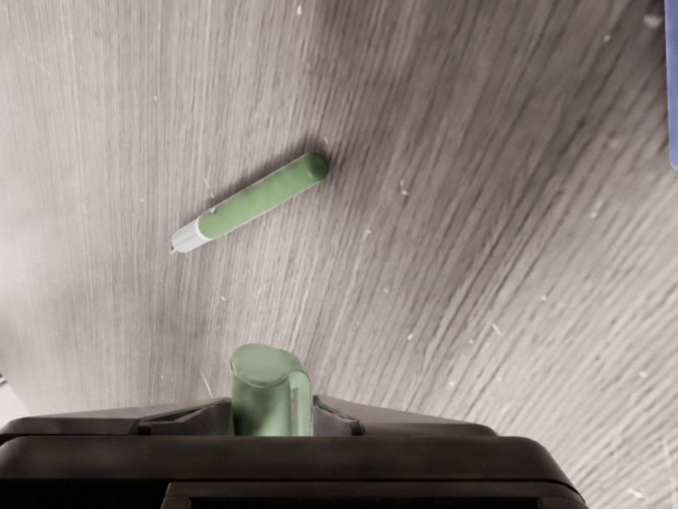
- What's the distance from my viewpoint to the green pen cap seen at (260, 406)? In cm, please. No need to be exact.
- 14 cm
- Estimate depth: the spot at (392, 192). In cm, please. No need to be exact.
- 20 cm
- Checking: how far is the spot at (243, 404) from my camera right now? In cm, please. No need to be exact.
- 14 cm
